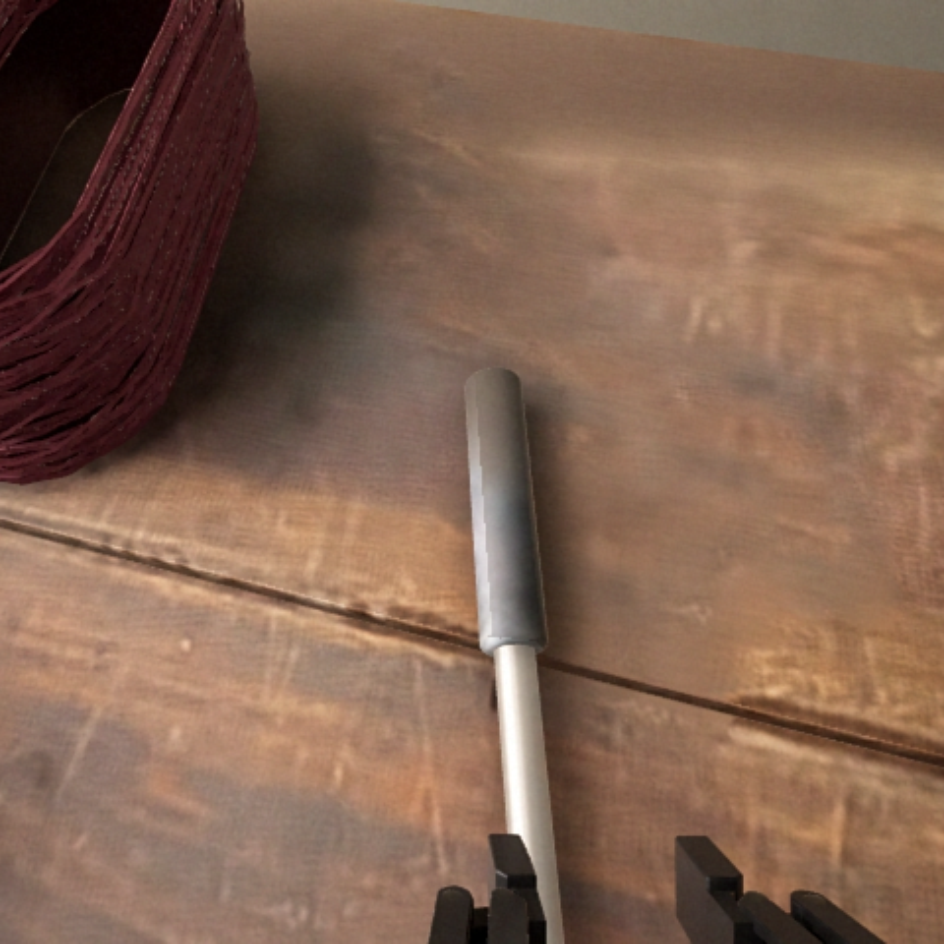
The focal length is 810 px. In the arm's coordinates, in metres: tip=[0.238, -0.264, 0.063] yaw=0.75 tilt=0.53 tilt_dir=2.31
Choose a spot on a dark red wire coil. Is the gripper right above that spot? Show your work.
Dark red wire coil: pixel (28, 376)
Going straight down, the gripper lands at: (552, 897)
Error right in the image ≈ -0.170 m
Error up in the image ≈ 0.153 m
Image right, in the arm's axes = (cos(yaw), sin(yaw)) = (cos(0.75), sin(0.75)) = (0.732, 0.682)
Image up, in the arm's axes = (-sin(yaw), cos(yaw)) = (-0.682, 0.732)
Move = error right × image right + error up × image up = -0.170 × (0.732, 0.682) + 0.153 × (-0.682, 0.732) = (-0.229, -0.004) m
Target = tip + move = (0.238, -0.264) + (-0.229, -0.004) = (0.009, -0.268) m
Distance to move = √((-0.229)² + (-0.004)²) = 0.229 m
Lined up (within 0.02 m)? 0.229 ≥ 0.02, so no
